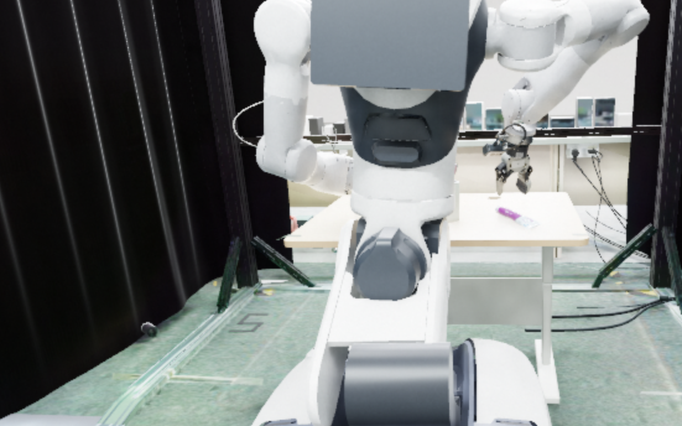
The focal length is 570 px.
Is the point at (212, 252) less than 1.6 metres from the camera? Yes or no?
Answer: no
Is the point at (504, 19) less than 0.6 metres from the camera? Yes or no?
Answer: no
Is the point at (619, 417) less than 0.69 metres from the camera? Yes or no?
Answer: no
Is the point at (409, 9) less than 2 metres from the camera? Yes or no?
Answer: yes
Is the point at (645, 209) less than 5 metres from the camera? Yes or no?
Answer: yes
Is the point at (93, 9) less than 5 metres from the camera? Yes or no?
Answer: yes
What's the distance to the point at (609, 20) from the camera position, in meters? Digits only.
Answer: 1.13
How far off is the point at (212, 252) from the point at (609, 20), in meters? Digits only.
Answer: 2.35
